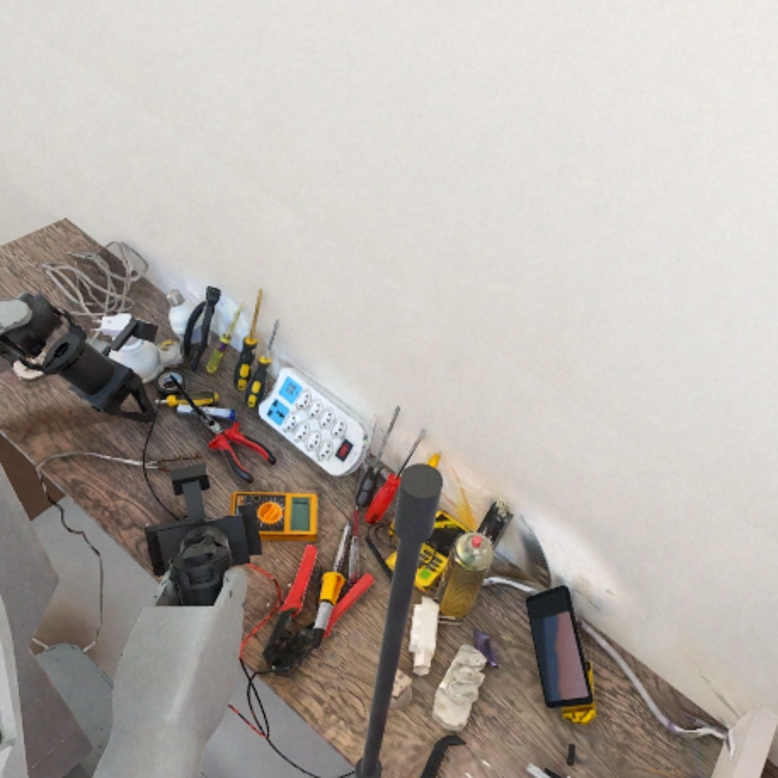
The distance between the lens and the soldering iron located at (329, 594) is 1.2 m.
For the white plug adapter located at (423, 664) versus the black handled pliers located at (206, 324), the deeper object is the black handled pliers.
distance from the smartphone located at (566, 683) to the white plug adapter located at (423, 664) is roughly 0.2 m
